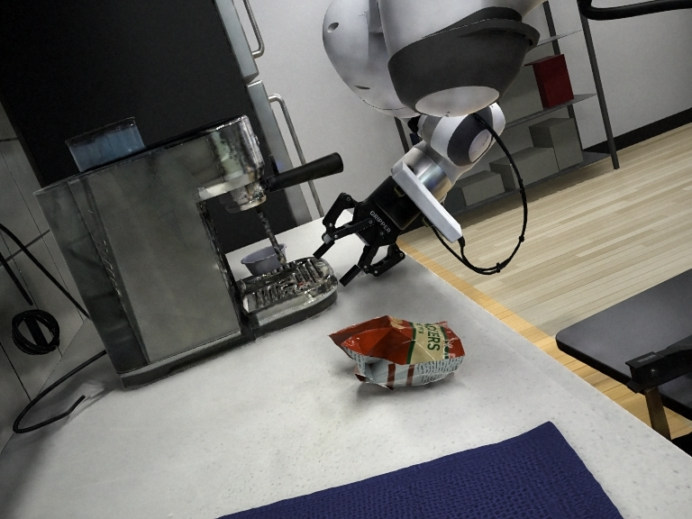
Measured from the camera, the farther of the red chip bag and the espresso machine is the espresso machine.
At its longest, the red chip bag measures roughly 10.3 centimeters.
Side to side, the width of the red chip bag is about 7.2 centimeters.
